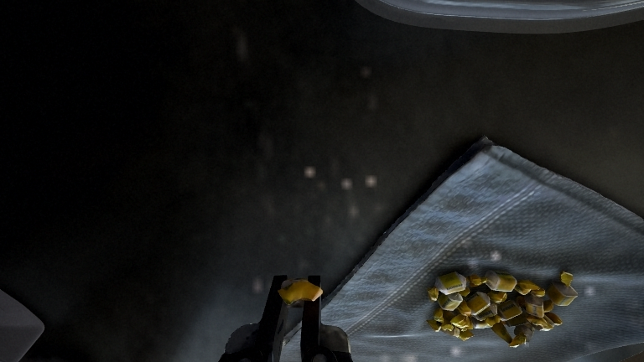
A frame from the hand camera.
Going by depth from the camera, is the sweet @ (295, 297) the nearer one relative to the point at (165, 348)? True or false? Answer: True.
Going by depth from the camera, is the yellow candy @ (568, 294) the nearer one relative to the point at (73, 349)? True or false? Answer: True.
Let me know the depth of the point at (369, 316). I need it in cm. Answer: 24.2 centimetres.
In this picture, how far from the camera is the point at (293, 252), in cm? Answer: 19.6 centimetres.
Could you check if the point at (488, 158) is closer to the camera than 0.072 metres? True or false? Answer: False.
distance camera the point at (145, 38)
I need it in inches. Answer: 4.4 inches.
